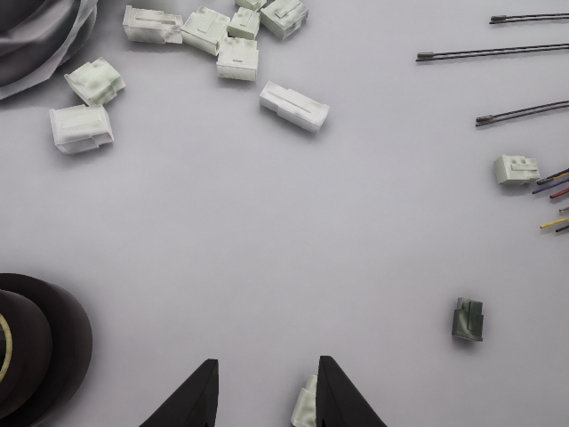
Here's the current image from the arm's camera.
<question>Does pixel (91, 338) lie beyond 40 cm of the camera? Return a boolean.</question>
<answer>False</answer>
<question>Camera-to-loose dark plug at (463, 320) range?</question>
<answer>18.6 cm.</answer>
<question>Is the black tape roll at (72, 350) further away from the camera than the thin dark wires at (565, 101)? Return a boolean.</question>
<answer>False</answer>
<question>Compared with pixel (292, 25), is pixel (97, 136) farther from the camera? Return a boolean.</question>
<answer>False</answer>
<question>Depth of the white connector at (103, 83) from the viewer?</question>
<answer>20.1 cm.</answer>
<question>distance camera pixel (158, 21)</question>
<answer>21.4 cm.</answer>
<question>Say the depth of pixel (83, 325).</question>
<answer>16.7 cm.</answer>
